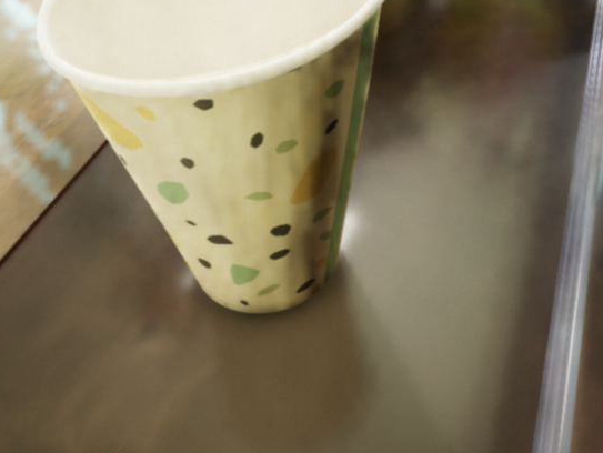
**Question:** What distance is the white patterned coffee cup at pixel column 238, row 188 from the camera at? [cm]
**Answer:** 13.2 centimeters.

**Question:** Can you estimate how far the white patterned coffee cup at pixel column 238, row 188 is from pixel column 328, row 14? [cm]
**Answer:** 6.9 centimeters.

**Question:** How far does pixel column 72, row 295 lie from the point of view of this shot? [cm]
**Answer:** 20.8 centimeters.

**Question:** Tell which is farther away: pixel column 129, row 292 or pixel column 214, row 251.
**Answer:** Pixel column 129, row 292.

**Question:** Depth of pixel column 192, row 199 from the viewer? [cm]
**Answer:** 13.6 centimeters.

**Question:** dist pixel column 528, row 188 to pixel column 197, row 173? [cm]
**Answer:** 15.6 centimeters.

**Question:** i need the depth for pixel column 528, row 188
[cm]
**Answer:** 22.7 centimeters.

